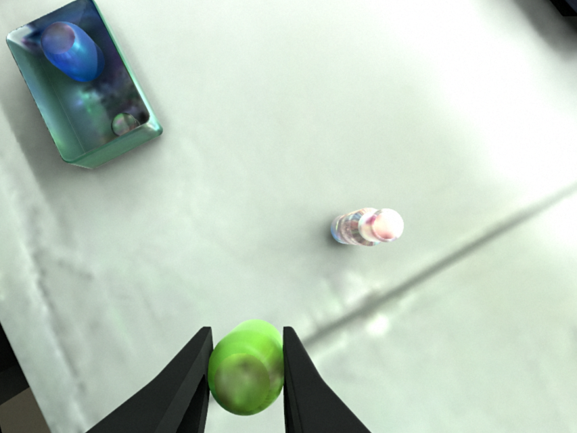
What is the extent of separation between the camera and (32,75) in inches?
9.71

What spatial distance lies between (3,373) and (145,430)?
360mm

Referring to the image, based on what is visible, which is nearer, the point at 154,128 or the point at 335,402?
the point at 335,402

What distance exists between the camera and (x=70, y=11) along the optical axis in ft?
0.81

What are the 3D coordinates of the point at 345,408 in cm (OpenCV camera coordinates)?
(1.2, 4.0, 7.5)

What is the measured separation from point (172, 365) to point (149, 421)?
0.02 metres

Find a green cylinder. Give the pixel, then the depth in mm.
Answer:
(254, 374), 106 mm

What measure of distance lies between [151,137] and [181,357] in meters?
0.21

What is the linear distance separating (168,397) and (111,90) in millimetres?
265

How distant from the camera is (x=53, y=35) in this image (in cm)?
23.2

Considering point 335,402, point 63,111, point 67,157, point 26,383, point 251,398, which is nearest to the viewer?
point 335,402

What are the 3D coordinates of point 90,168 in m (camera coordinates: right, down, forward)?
(-0.154, -0.038, 0.262)

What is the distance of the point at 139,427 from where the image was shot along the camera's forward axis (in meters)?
0.07

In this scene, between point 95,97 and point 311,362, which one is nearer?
point 311,362

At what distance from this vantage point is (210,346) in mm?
115

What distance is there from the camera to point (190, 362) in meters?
0.09

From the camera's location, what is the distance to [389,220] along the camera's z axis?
17.3cm

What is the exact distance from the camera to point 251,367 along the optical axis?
0.11 m

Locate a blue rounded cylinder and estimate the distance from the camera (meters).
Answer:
(73, 59), 0.238 meters
